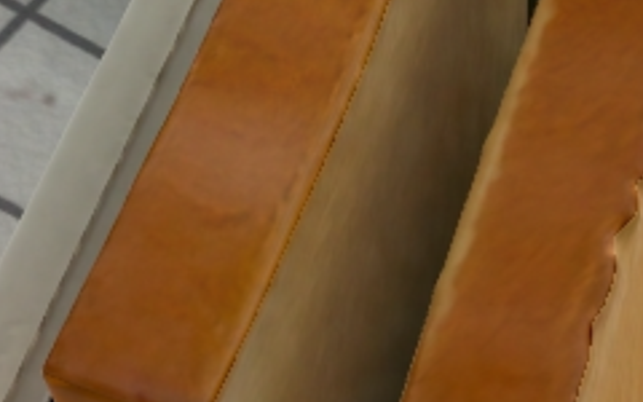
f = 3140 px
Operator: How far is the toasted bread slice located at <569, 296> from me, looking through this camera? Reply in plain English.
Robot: I'd estimate 12.0 in.
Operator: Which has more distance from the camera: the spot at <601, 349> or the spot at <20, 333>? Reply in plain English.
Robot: The spot at <20, 333> is further away.
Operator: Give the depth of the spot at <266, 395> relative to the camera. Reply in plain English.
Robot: 12.5 in from the camera.
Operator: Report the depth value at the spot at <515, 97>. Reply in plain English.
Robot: It's about 12.8 in away.
